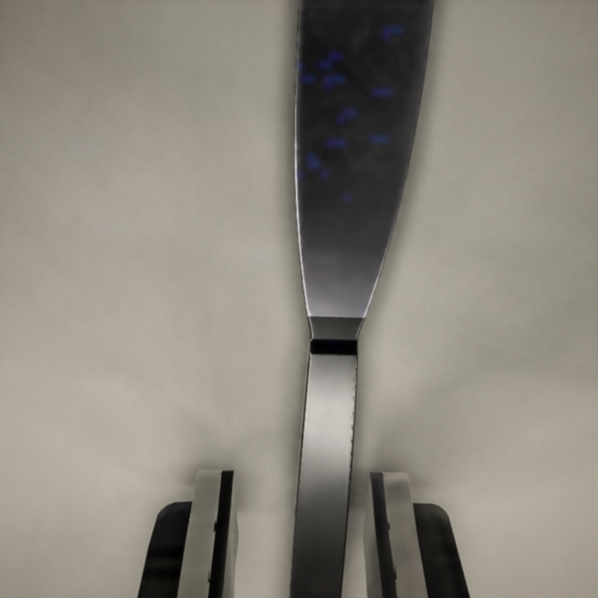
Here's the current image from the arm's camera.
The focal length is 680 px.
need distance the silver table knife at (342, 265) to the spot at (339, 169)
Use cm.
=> About 1.6 centimetres
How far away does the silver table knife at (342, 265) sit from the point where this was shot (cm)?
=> About 10.7 centimetres
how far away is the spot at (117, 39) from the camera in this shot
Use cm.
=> About 9.3 centimetres
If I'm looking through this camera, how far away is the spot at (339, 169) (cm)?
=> About 9.9 centimetres
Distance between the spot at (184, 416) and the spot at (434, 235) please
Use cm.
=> About 5.7 centimetres
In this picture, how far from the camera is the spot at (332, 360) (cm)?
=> About 11.6 centimetres
